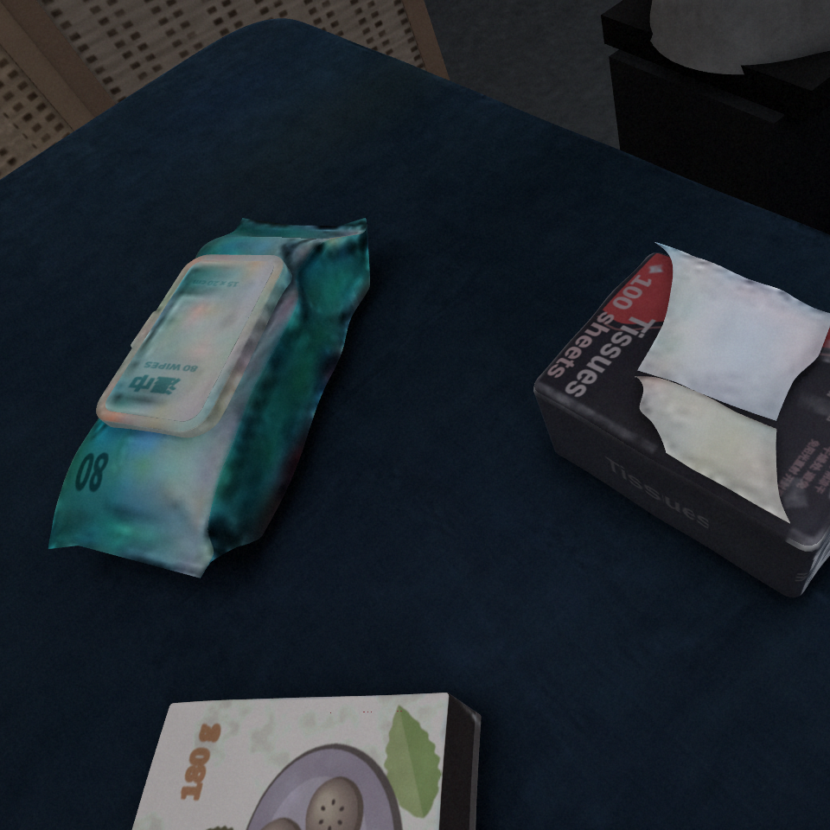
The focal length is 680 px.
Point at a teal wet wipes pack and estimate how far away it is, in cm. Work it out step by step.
Pixel: (274, 343)
Edge pixels: (130, 350), (310, 427)
Span in pixels = √((310 - 130)² + (427 - 350)²) = 196 px
Physical span ≈ 9.0 cm
Distance from the camera = focal length × physical span / span in pixels = 680 × 9.0 / 196 = 31.2 cm
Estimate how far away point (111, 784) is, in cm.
26.4
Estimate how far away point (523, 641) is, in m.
0.258
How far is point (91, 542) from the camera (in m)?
0.295
